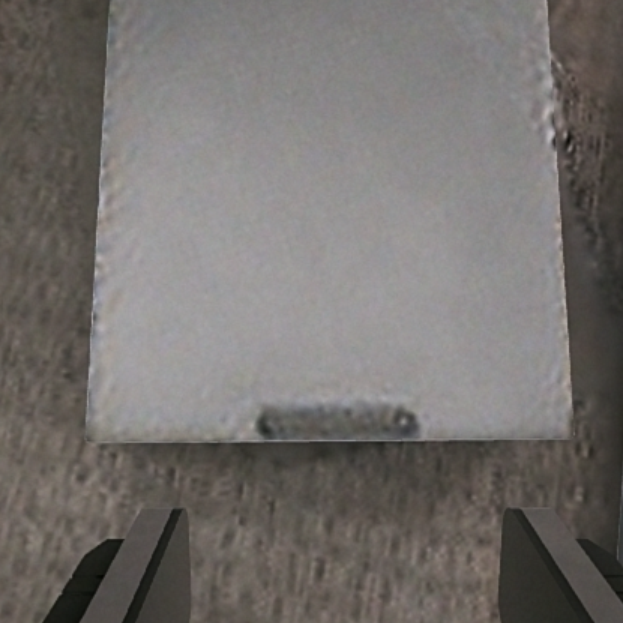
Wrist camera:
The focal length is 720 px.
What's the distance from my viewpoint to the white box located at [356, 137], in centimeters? In this image, the depth of the white box located at [356, 137] is roughly 14.7cm.
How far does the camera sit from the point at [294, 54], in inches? From the lens, the point at [294, 54] is about 5.8in away.
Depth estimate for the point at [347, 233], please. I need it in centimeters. The point at [347, 233] sits 14.3cm from the camera.
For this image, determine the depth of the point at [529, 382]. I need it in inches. The point at [529, 382] has a depth from the camera of 5.6in.
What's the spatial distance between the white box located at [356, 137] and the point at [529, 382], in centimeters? Straight-line distance, the white box located at [356, 137] to the point at [529, 382]: 6.0cm.
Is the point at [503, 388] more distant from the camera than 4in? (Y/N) Y
